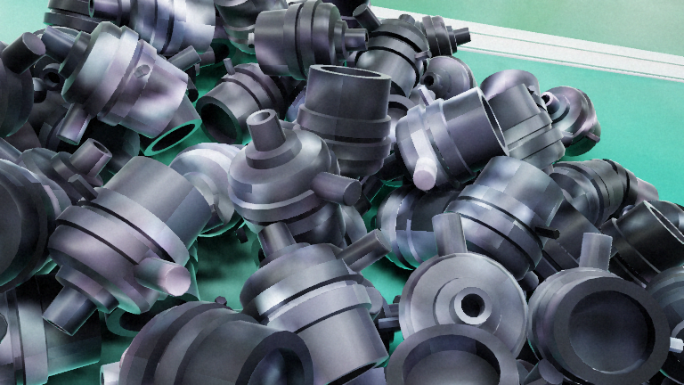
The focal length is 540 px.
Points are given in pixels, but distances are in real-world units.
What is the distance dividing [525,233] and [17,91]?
15.9 centimetres

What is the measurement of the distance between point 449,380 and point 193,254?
9.1cm

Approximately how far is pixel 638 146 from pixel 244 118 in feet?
0.844

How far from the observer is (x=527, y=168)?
0.563 ft

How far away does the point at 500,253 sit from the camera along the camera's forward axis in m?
0.163

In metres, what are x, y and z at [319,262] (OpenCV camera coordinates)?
(-0.006, 0.017, 0.135)

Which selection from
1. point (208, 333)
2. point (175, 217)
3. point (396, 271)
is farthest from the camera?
point (396, 271)

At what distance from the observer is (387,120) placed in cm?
17.8

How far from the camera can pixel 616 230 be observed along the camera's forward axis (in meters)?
0.213

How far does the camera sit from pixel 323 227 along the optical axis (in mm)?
162

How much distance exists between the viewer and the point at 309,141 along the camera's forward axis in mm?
160

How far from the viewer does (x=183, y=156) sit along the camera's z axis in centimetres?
18.6

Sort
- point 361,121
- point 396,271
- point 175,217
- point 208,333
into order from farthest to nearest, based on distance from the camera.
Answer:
point 396,271 → point 361,121 → point 175,217 → point 208,333

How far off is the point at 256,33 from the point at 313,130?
0.244 feet

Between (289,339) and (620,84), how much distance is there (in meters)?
0.383

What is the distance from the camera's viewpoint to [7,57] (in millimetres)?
159

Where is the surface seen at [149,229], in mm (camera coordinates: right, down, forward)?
(-47, 9, 133)

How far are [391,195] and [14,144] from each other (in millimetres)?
133

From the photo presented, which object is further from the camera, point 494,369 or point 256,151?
point 256,151

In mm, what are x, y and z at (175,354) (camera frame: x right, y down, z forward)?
(-33, 33, 109)

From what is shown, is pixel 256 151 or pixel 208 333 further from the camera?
pixel 256 151

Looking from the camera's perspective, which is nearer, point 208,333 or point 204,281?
point 208,333

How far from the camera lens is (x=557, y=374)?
14.8 cm
